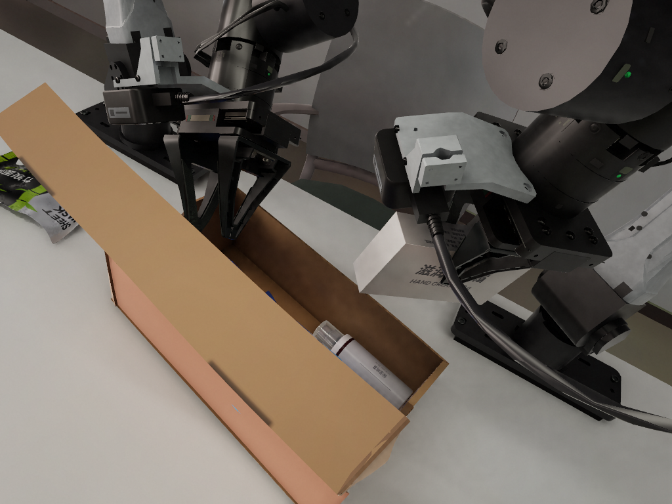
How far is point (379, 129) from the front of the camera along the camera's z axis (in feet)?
3.770

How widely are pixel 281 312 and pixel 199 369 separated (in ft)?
0.715

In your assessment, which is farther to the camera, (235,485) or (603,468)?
(603,468)

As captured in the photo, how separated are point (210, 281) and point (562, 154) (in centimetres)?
18.8

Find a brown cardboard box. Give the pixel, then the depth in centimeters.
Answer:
(222, 308), 21.4 centimeters

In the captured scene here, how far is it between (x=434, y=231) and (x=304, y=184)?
1010 millimetres

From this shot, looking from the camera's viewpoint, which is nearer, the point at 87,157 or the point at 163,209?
the point at 163,209

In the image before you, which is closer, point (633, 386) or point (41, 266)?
point (41, 266)

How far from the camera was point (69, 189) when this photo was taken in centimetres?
25.1

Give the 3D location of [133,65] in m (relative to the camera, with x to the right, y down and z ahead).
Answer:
(-0.226, -0.209, 0.510)

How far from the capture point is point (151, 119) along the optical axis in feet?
1.027

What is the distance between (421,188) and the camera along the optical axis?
0.242 metres

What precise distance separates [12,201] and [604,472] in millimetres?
704

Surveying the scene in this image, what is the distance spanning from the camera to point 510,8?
17.3cm

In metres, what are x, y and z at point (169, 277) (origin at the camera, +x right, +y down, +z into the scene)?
(-0.081, 0.013, 0.222)

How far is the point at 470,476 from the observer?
43.4 cm

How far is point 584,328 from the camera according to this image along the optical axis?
41.8 centimetres

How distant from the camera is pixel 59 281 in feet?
1.556
